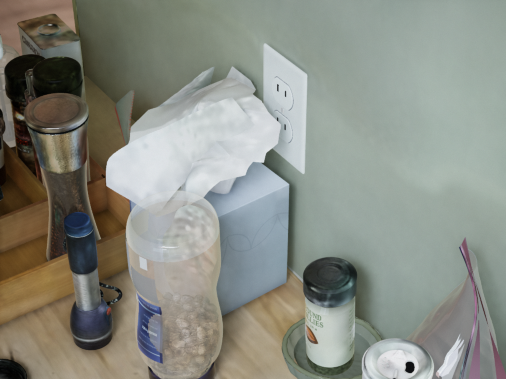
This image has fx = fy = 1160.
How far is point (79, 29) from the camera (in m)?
1.513
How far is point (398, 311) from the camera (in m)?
1.094
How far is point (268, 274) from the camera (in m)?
1.200
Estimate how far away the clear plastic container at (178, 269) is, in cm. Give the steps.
Physical size ≈ 7.3 cm
Edge pixels: (134, 287), (217, 283)
Apparent size = √((217 - 134)² + (287 - 283)²) = 83 px
Distance = focal length × physical size / apparent size = 1160 × 7.3 / 83 = 102.0 cm
